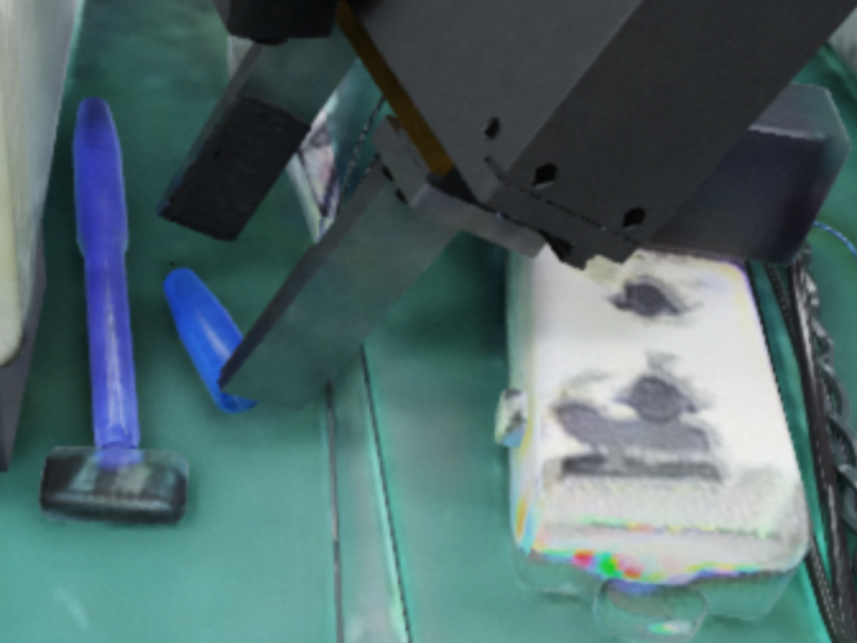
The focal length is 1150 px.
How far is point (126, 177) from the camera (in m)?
0.372
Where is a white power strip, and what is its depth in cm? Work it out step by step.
Pixel: (623, 396)
Edge pixels: (510, 456), (785, 422)
Apparent span = sqrt((785 - 510)^2 + (456 - 422)^2) = 277 px
Real span ≈ 6.4 cm
Distance from the camera = focal length * real span / apparent span = 1150 * 6.4 / 277 = 26.6 cm
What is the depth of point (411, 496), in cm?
27.4
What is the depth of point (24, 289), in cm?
23.9
